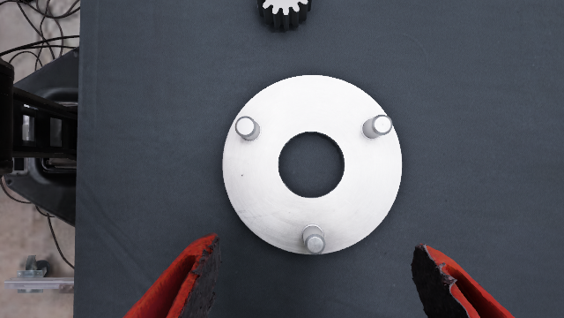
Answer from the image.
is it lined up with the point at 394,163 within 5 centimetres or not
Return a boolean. False
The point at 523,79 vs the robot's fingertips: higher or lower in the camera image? Higher.
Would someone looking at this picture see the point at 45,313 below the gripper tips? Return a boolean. True.
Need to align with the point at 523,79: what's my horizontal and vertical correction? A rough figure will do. 17 centimetres right and 3 centimetres up.
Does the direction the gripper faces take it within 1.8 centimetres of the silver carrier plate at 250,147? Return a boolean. False
